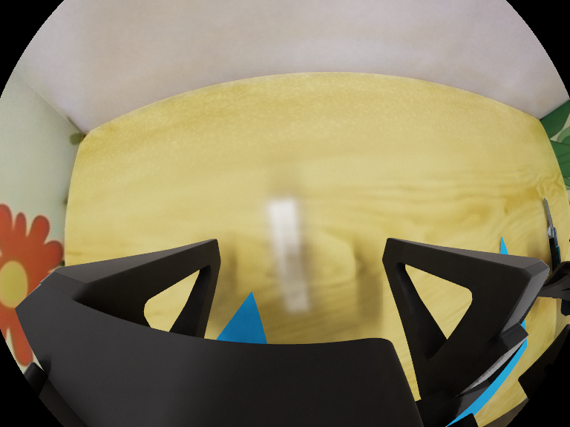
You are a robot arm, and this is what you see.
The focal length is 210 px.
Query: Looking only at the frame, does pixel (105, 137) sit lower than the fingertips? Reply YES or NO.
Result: NO
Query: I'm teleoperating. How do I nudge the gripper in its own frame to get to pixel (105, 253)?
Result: 0.181m to the left / 0.035m down / 0.035m forward
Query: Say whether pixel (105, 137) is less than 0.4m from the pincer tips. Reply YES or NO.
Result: YES
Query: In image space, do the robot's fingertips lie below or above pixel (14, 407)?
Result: above
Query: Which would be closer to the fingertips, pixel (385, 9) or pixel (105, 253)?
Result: pixel (105, 253)
